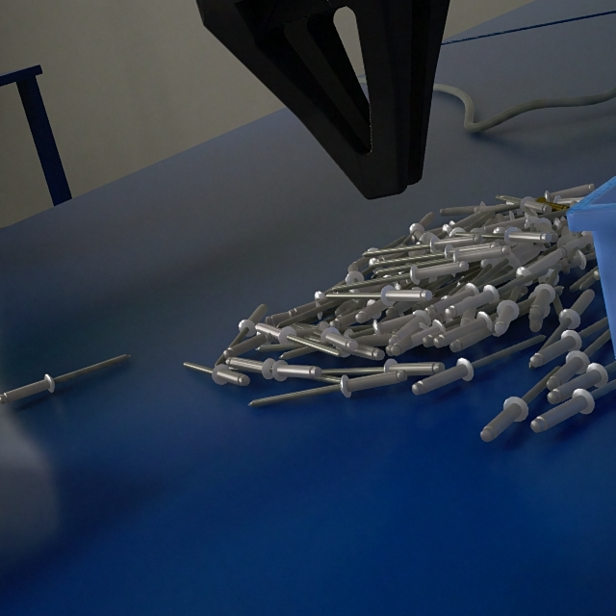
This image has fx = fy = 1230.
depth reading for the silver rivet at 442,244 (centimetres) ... 40.0
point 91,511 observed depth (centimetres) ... 29.8
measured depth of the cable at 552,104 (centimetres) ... 62.8
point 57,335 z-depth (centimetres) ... 46.9
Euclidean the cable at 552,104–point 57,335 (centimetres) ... 29.4
